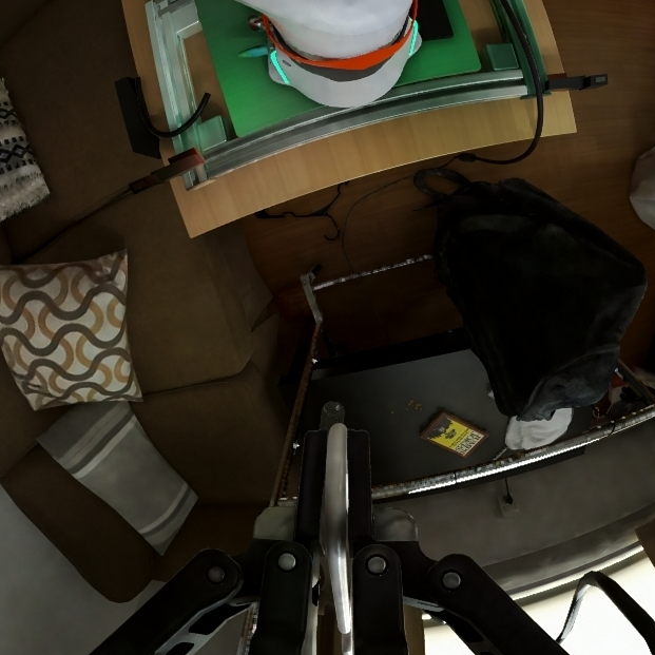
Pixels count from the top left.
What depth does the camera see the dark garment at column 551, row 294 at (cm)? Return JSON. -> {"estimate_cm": 64.6}
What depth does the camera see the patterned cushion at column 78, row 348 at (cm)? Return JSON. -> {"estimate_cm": 76.0}
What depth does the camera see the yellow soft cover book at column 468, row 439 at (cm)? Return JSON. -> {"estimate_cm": 97.4}
